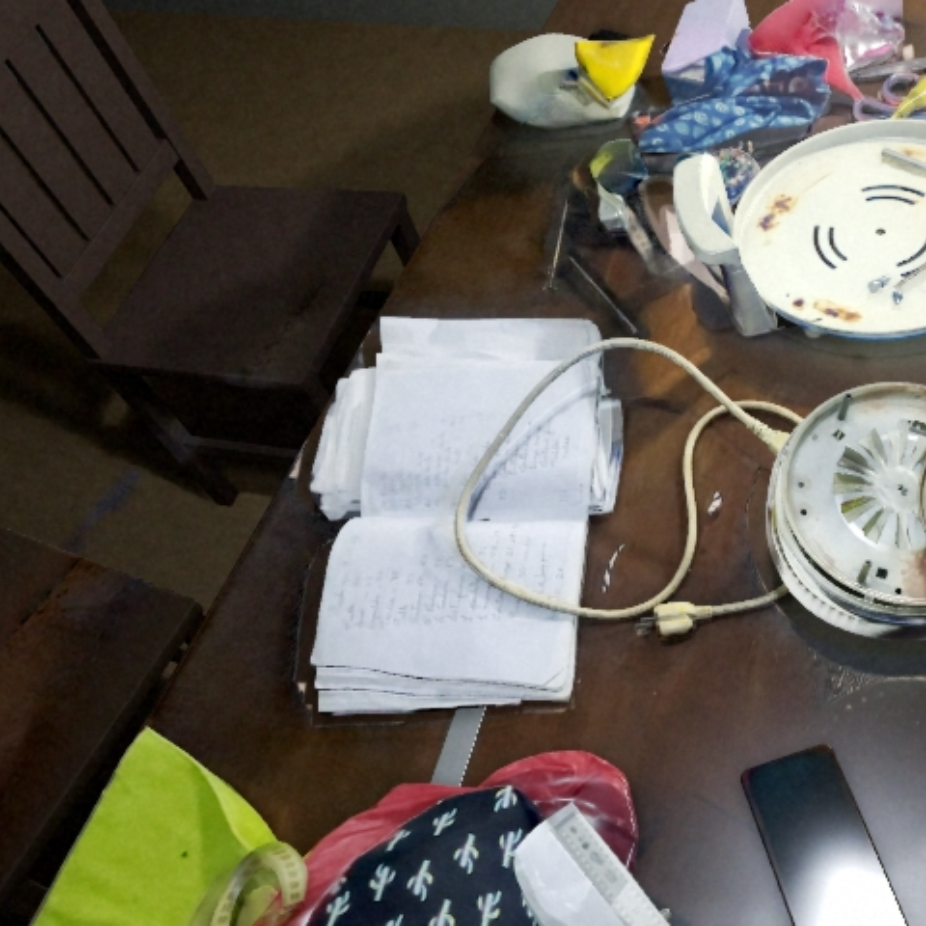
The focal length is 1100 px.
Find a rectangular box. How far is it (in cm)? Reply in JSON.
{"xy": [581, 882], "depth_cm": 77.7}
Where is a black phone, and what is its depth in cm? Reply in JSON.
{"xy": [805, 803], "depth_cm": 79.9}
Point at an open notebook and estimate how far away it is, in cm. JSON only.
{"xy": [411, 629], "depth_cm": 94.4}
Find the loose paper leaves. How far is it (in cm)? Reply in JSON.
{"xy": [352, 419], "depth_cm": 108.0}
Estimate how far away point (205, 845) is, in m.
0.885
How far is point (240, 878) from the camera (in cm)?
84.3
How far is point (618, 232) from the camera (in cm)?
119.2
